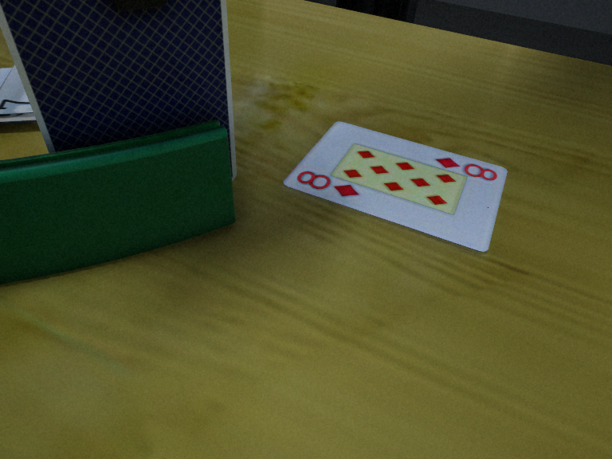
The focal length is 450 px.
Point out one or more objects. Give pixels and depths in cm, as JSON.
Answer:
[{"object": "green curved card rack", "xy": [140, 210], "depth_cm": 15.0}]

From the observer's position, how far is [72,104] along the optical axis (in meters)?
0.139

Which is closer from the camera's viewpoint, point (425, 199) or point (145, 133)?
point (145, 133)

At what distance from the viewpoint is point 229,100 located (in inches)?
6.50

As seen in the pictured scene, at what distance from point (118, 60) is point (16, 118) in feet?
0.359

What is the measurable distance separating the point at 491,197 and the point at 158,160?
13.7cm

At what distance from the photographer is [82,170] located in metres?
0.133

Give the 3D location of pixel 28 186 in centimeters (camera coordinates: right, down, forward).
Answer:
(-8.0, -1.2, 13.0)

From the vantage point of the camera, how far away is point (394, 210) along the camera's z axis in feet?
0.606

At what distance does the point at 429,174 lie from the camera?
0.205 meters

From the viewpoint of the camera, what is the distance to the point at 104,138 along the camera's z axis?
5.91 inches

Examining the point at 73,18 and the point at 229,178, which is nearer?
the point at 73,18

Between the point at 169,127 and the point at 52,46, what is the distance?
4.3cm

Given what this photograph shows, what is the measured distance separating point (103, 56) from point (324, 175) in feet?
0.324

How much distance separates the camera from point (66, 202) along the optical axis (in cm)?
13.7

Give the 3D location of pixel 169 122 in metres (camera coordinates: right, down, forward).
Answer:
(-0.048, -0.037, 0.158)

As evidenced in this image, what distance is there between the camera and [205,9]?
141 mm

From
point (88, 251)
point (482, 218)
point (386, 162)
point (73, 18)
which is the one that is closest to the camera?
point (73, 18)
